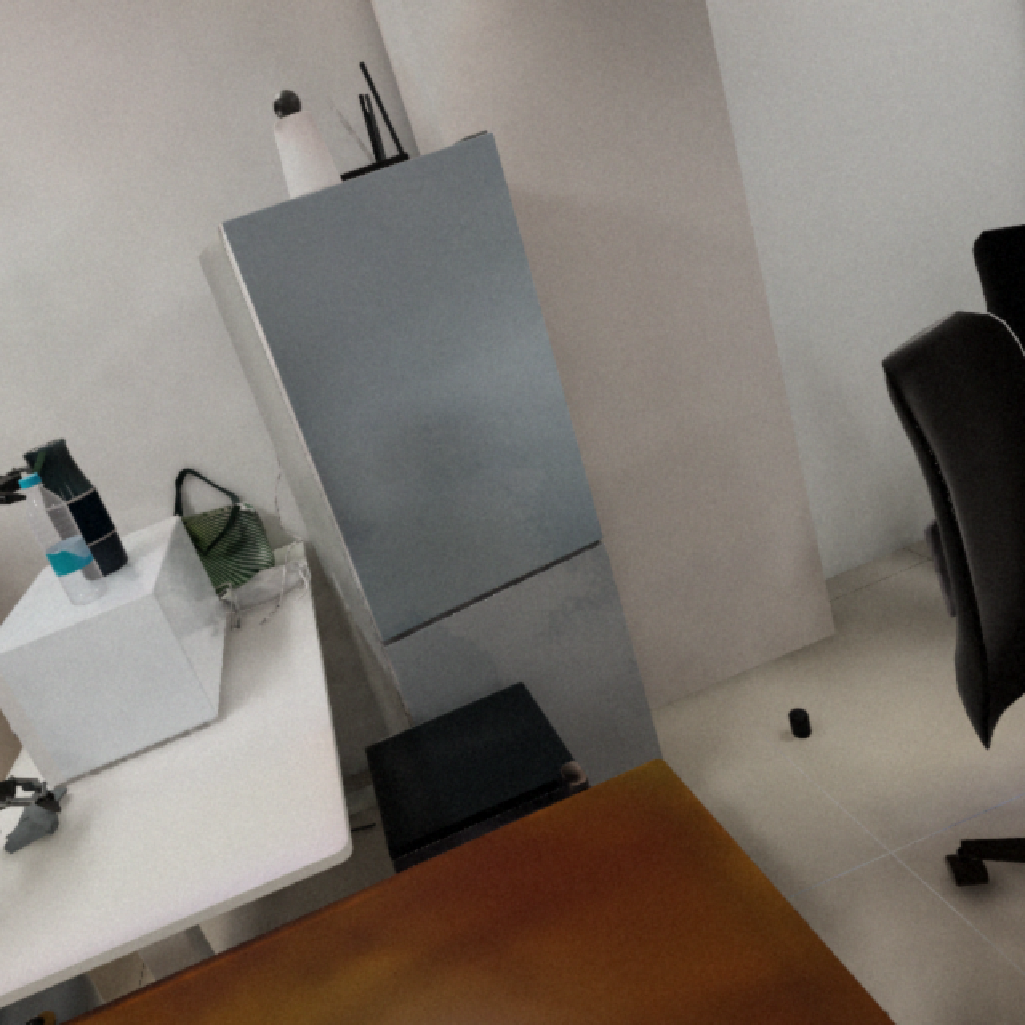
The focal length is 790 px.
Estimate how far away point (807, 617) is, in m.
2.121
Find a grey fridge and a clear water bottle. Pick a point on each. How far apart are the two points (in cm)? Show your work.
Grey fridge: pixel (420, 321), depth ≈ 138.9 cm
Clear water bottle: pixel (74, 578), depth ≈ 129.9 cm
Gap in the image plane ≈ 72.5 cm
Depth gap = 138.9 − 129.9 = 9.0 cm
Total distance = √(gap in the image plane² + depth gap²) = √(72.5² + 9.0²) = 73.1 cm
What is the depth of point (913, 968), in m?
1.313
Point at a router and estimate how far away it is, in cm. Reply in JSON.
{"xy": [375, 130], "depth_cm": 170.2}
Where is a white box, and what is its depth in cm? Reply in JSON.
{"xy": [112, 649], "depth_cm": 128.1}
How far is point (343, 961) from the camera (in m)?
0.833
